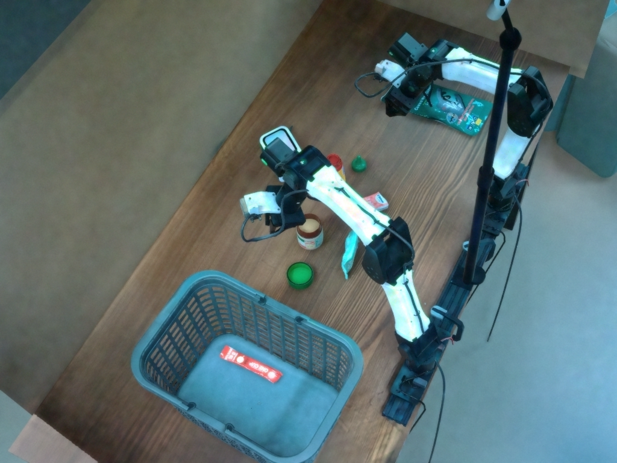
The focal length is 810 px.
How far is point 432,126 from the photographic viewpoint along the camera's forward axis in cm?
230.2

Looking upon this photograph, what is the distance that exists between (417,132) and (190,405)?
1063 mm

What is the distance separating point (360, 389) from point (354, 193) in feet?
1.763

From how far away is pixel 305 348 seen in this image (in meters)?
1.801

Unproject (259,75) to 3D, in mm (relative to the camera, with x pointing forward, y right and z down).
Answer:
(2368, -141, -453)

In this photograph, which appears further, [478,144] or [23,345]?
[478,144]

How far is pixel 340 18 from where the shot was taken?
2547 millimetres

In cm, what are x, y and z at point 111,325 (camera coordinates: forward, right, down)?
(203.2, -49.3, 23.5)

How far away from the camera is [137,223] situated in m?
2.031

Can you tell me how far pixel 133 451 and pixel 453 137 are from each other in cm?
118.6

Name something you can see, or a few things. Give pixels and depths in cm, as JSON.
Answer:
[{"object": "red stick sachet", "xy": [253, 366], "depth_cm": 191.8}, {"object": "plastic basket", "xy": [287, 412], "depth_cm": 186.3}, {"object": "wet wipes pack", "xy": [350, 254], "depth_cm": 201.9}, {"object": "jar", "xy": [305, 234], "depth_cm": 205.1}]

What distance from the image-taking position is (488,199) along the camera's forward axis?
210.8cm

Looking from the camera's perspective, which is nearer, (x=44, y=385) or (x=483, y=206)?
(x=483, y=206)

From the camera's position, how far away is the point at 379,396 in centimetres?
189.6

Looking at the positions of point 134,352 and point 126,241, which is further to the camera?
point 126,241

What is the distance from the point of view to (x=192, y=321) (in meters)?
1.826

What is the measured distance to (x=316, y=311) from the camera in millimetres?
2020

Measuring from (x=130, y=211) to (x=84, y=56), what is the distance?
0.500 metres
